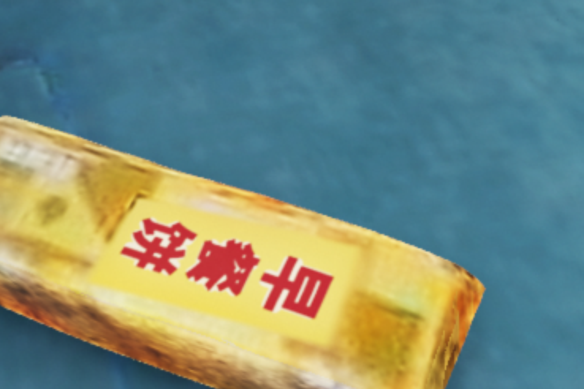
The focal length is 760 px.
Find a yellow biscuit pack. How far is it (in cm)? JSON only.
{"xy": [138, 268], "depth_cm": 24.3}
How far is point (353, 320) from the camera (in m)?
0.238
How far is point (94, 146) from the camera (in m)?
0.265
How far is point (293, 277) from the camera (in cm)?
24.2
